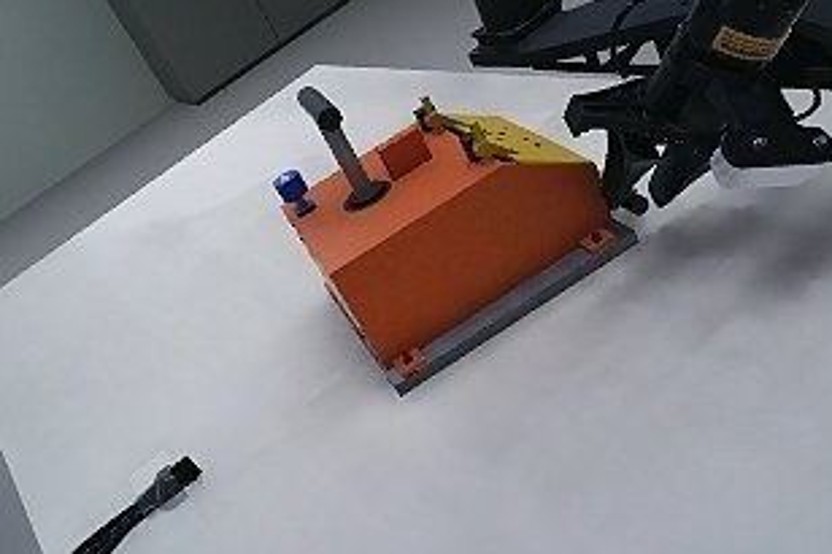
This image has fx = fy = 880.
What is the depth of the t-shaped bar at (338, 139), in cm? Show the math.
Real size ≈ 9.7 cm
Edge pixels: (312, 87), (370, 202)
Size in pixels = sqrt((370 - 312)^2 + (202 - 87)^2) = 129 px
Distance from the camera = focal length * real size / size in pixels = 880 * 9.7 / 129 = 66.2 cm
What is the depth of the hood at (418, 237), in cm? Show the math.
Real size ≈ 17.0 cm
Edge pixels: (335, 292), (532, 164)
Size in pixels = sqrt((532 - 335)^2 + (292 - 164)^2) = 235 px
Distance from the camera = focal length * real size / size in pixels = 880 * 17.0 / 235 = 63.7 cm
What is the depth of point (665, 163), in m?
0.640
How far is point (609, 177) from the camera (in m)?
0.633
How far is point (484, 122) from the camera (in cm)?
75.7
